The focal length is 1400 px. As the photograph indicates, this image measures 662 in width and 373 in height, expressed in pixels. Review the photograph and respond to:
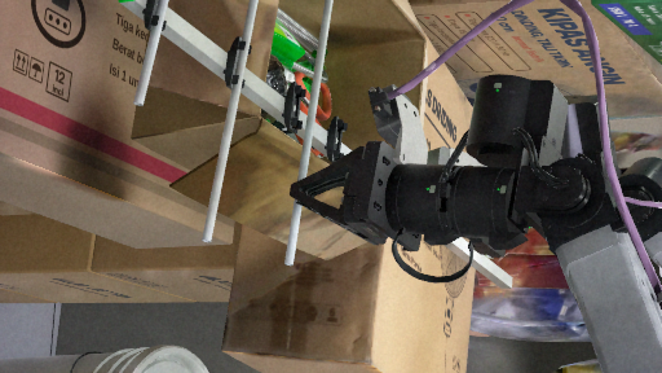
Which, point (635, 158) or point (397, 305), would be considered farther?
point (635, 158)

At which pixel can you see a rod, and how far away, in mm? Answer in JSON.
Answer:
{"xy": [304, 158], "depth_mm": 1200}

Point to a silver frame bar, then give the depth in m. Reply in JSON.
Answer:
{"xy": [217, 64], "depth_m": 1.128}

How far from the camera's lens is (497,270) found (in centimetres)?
170.3

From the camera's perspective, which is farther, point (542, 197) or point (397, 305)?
point (397, 305)

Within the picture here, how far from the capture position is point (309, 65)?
156.8cm

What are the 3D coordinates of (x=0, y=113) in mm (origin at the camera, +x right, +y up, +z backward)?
(-263, 58, -1115)

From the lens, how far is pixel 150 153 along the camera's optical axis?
1.307 m

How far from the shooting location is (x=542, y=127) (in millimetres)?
1092

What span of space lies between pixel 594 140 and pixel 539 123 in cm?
27.5

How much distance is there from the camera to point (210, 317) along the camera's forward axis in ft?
7.768

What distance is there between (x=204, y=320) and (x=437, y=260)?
2.142 feet

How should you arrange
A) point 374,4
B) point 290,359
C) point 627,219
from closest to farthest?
1. point 627,219
2. point 374,4
3. point 290,359

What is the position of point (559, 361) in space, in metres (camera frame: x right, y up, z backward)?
(0.361, -0.277, -2.217)

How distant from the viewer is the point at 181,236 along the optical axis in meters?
1.414

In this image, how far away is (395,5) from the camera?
1.488 meters

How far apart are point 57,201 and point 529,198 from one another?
46.3 cm

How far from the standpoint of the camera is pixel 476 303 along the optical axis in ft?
6.980

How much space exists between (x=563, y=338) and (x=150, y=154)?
103.9 cm
